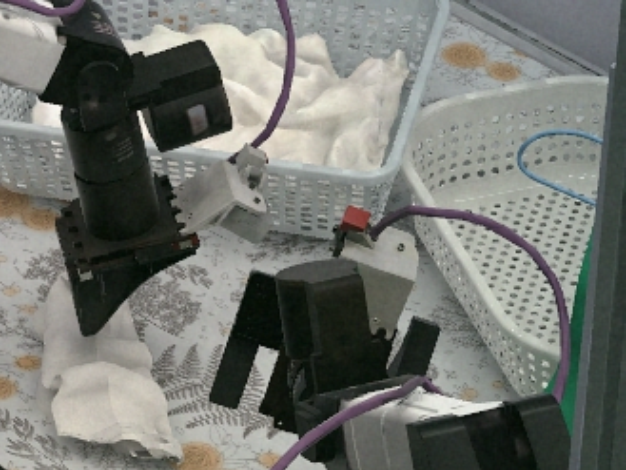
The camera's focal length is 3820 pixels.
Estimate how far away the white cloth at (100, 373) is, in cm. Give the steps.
Actual size ≈ 9.7 cm
Opposite edges: (34, 396), (151, 357)
Size in the image = √((151 - 34)² + (396 - 357)²) = 123 px
Distance from the camera = focal length × actual size / size in the image = 3820 × 9.7 / 123 = 301.3 cm
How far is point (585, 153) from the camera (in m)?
3.194
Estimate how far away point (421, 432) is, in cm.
229.3
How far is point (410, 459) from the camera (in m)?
2.392
